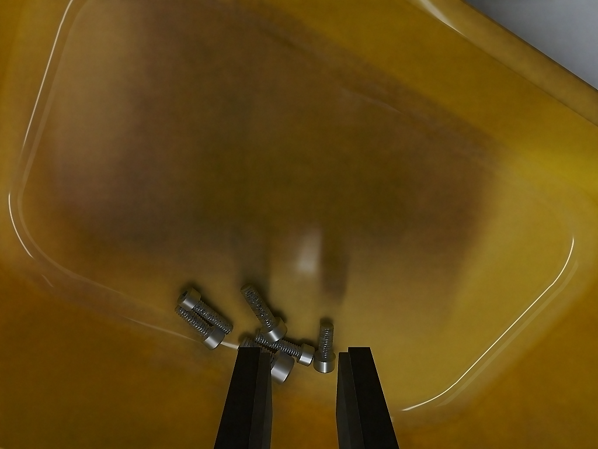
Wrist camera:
distance camera point column 284, row 377
Options: 173 millimetres | 118 millimetres | 80 millimetres
173 millimetres
How far is the silver screw at pixel column 319, row 363 from me, looking through this camera?
Options: 175 millimetres | 251 millimetres | 359 millimetres | 514 millimetres
175 millimetres
How far back from the lens is point column 32, row 331?
Options: 226 millimetres | 69 millimetres | 152 millimetres | 103 millimetres
152 millimetres
